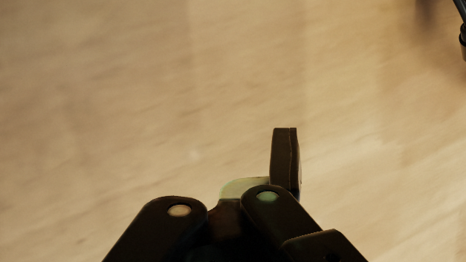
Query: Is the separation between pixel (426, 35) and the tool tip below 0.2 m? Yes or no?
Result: yes
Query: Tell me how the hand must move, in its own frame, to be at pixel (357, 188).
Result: 0.009 m right, 0.074 m down, 0.107 m forward
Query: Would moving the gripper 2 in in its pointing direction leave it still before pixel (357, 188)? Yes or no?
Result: yes
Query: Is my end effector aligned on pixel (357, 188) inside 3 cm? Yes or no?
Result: no
